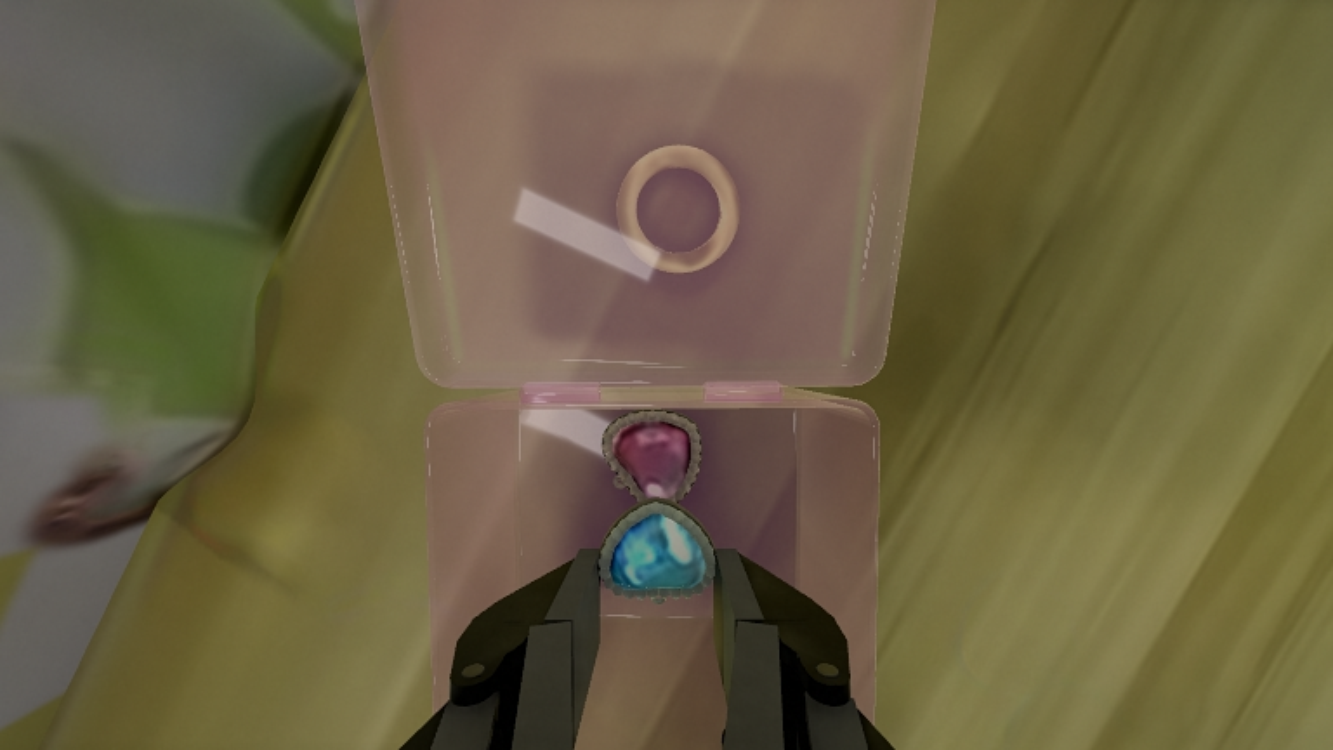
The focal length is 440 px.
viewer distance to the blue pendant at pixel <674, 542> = 118mm
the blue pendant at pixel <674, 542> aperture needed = 32mm
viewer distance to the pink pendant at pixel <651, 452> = 136mm
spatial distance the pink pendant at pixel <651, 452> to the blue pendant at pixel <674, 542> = 29mm
